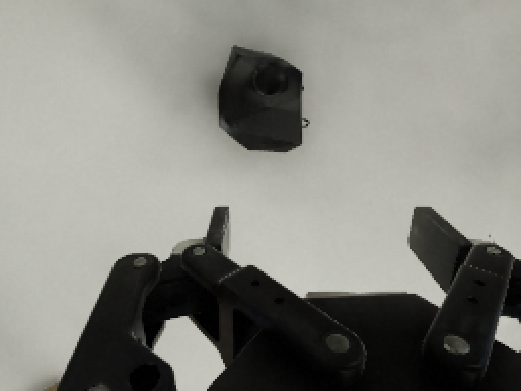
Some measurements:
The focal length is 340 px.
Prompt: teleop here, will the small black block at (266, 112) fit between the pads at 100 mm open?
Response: Yes.

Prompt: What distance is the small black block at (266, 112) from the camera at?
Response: Approximately 8.9 in.

